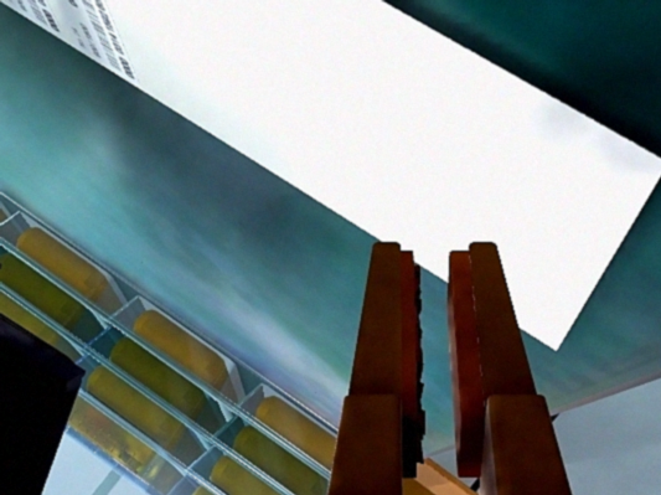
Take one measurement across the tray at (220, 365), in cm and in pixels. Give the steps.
Real size ≈ 2.2 cm
Edge pixels: (155, 345), (177, 315)
Size in the image = √((177 − 155)² + (345 − 315)²) = 37 px
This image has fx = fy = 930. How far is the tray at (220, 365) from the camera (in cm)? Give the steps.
Distance = focal length × real size / size in the image = 930 × 2.2 / 37 = 55.3 cm
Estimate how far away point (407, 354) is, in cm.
12.5
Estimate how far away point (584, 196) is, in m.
0.163
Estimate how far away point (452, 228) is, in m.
0.208
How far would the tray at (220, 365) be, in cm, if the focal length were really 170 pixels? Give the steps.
Distance = focal length × real size / size in the image = 170 × 2.2 / 37 = 10.1 cm
